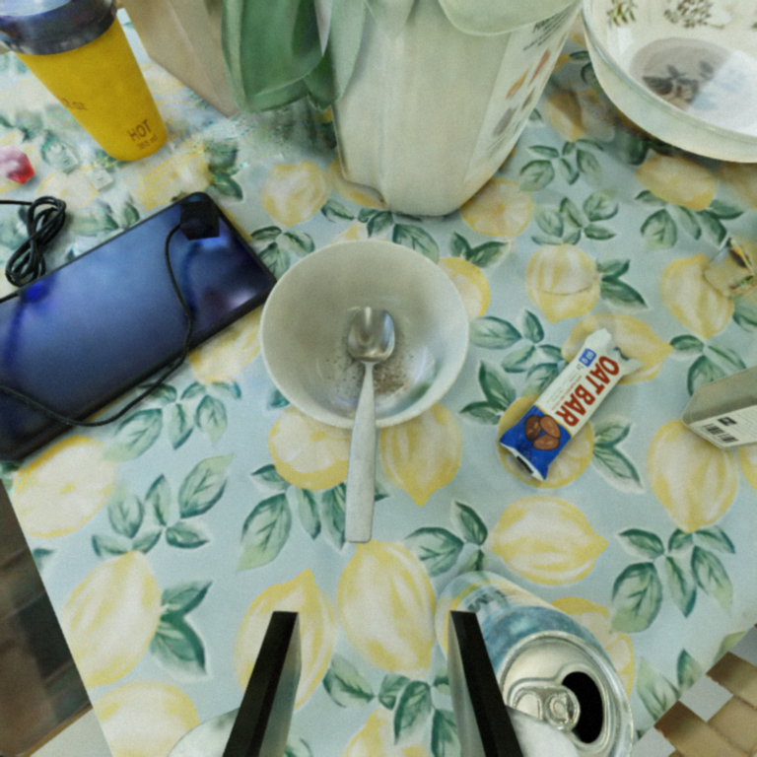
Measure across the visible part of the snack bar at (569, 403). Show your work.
Actual size ≈ 3.8 cm
Endpoints: (549, 385), (587, 418)
Size in the image = √((587 - 549)² + (418 - 385)²) = 50 px
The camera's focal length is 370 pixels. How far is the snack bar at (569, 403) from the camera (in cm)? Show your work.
Depth = focal length · actual size / size in the image = 370 · 3.8 / 50 = 28.1 cm
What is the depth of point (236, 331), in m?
0.331
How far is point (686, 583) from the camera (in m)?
0.269
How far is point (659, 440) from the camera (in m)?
0.303
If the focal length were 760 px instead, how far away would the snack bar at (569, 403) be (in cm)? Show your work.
Depth = focal length · actual size / size in the image = 760 · 3.8 / 50 = 57.8 cm
